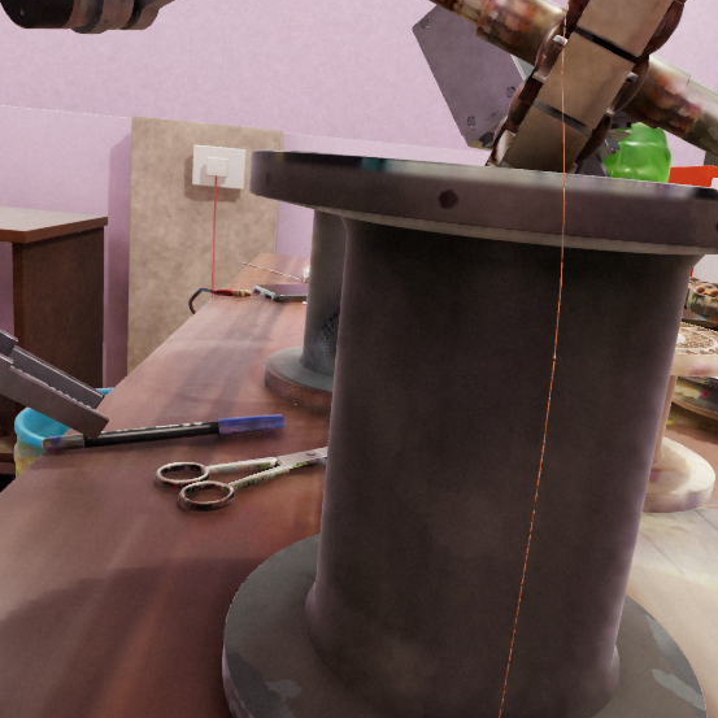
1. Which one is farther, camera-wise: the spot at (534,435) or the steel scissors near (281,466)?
the steel scissors near (281,466)
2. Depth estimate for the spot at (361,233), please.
19.3cm
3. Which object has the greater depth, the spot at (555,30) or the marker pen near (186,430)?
the marker pen near (186,430)
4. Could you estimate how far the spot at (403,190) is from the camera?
14.4cm
